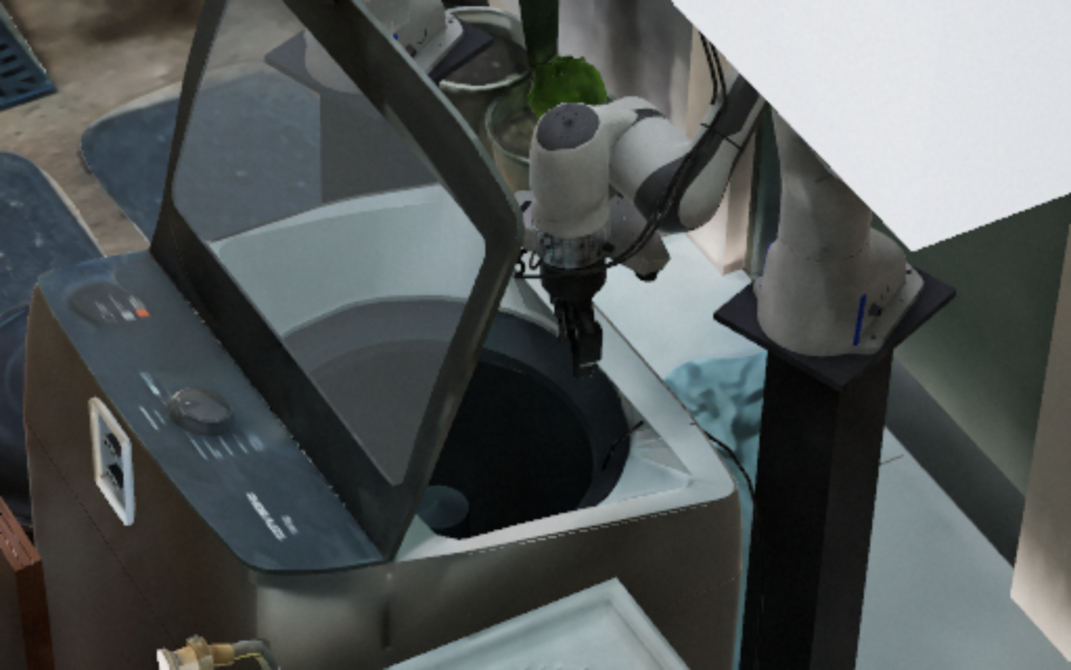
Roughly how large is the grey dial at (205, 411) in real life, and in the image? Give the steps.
Actual span ≈ 8.0 cm
Edges: (169, 400), (236, 422)
Span in pixels = √((236 − 169)² + (422 − 400)²) = 71 px
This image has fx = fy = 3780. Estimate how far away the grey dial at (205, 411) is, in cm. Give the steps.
Distance = focal length × actual span / span in pixels = 3780 × 8.0 / 71 = 425.9 cm
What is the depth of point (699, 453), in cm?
448.8
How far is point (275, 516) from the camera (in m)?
4.227
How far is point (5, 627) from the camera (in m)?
4.708
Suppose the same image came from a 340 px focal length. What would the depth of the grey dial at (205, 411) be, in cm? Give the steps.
Distance = focal length × actual span / span in pixels = 340 × 8.0 / 71 = 38.3 cm
